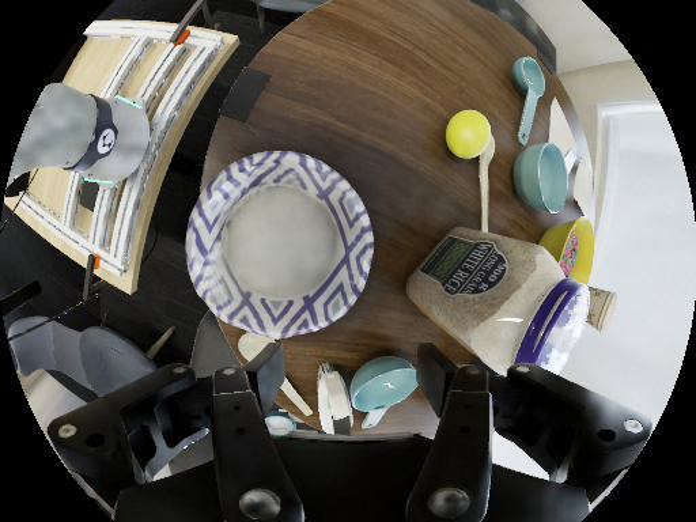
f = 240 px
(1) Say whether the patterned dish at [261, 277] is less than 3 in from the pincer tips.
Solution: No
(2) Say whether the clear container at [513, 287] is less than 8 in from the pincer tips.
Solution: Yes
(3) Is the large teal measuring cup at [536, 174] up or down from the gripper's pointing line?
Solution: Up
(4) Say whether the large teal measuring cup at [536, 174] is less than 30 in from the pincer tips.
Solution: Yes
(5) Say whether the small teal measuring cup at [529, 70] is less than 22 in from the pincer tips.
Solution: Yes
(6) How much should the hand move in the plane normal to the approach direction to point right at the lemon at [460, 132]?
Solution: Right by 4.1 in, up by 6.9 in
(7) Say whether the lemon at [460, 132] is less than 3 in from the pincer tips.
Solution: No
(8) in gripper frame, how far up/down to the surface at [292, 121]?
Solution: Up by 6.9 in
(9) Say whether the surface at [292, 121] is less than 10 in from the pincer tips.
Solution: Yes
